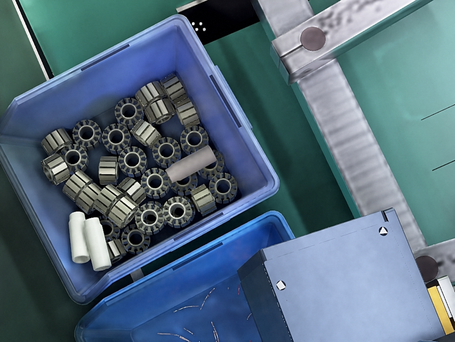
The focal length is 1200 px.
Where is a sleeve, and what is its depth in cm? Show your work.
Position in the image: (183, 167)
Opposite edges: (168, 176), (213, 152)
Apparent size = √((213 − 168)² + (176 − 152)²) = 51 px
Real size ≈ 3.1 cm
Depth = focal length × real size ÷ apparent size = 1200 × 3.1 ÷ 51 = 72.9 cm
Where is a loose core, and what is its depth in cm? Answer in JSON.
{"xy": [146, 236], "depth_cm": 73.5}
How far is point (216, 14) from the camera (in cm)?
81.4
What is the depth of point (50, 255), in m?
0.72
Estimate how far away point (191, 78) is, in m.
0.74
